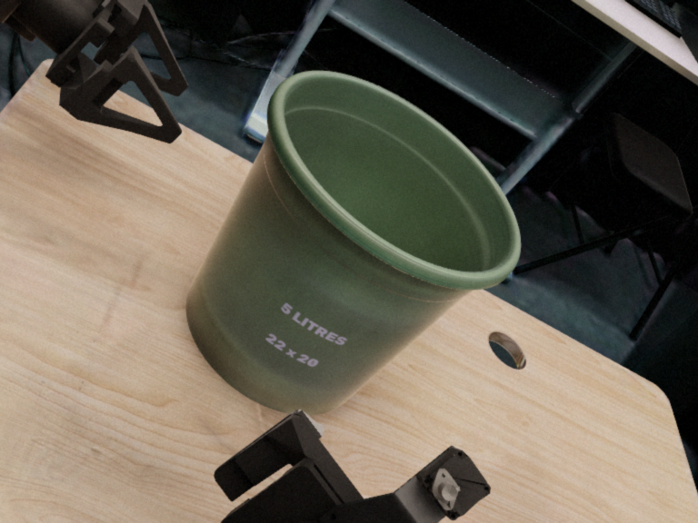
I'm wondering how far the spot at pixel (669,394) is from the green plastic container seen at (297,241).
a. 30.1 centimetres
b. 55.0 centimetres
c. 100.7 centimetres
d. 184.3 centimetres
d. 184.3 centimetres
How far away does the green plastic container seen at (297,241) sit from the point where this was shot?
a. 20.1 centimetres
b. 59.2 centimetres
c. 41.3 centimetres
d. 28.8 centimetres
b. 59.2 centimetres
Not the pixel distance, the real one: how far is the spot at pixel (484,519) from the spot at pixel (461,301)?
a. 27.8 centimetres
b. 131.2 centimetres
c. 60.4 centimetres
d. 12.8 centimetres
a. 27.8 centimetres
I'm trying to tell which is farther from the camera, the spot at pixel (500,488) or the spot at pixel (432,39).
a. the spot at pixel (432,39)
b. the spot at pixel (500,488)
a. the spot at pixel (432,39)
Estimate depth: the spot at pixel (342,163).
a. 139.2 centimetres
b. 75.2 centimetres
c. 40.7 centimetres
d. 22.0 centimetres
b. 75.2 centimetres
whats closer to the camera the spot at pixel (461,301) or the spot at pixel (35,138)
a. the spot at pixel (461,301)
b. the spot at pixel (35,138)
b. the spot at pixel (35,138)
